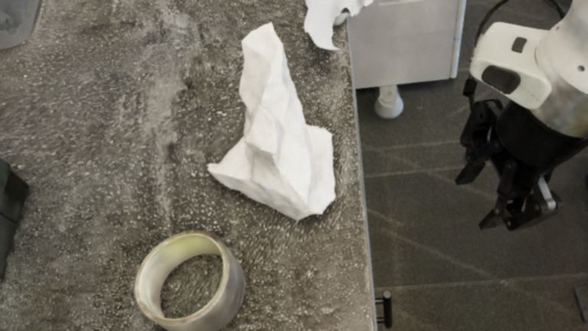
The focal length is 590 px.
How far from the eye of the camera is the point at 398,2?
4.469 ft

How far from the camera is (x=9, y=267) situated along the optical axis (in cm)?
59.3

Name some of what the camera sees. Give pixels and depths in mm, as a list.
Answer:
- white tissue [272,165]: 525 mm
- tape roll [216,320]: 507 mm

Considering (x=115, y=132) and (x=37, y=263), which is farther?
(x=115, y=132)

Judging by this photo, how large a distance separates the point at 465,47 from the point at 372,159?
457 mm

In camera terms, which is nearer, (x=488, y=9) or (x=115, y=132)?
(x=115, y=132)

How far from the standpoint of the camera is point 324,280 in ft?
1.76

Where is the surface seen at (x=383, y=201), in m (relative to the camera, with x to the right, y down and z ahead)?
(0.229, 0.093, 1.514)

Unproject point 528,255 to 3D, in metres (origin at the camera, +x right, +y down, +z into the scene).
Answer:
(0.550, 0.211, 1.386)

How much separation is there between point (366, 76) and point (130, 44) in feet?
3.15

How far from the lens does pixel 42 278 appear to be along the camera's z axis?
1.907 ft

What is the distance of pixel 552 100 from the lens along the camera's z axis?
19.09 inches

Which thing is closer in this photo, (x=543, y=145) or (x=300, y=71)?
(x=543, y=145)

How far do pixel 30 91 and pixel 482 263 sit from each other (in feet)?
3.52

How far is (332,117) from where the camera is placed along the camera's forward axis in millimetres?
623

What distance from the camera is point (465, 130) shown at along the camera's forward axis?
2.121 ft

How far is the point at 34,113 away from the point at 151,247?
242 millimetres

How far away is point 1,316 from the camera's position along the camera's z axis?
56.7 cm
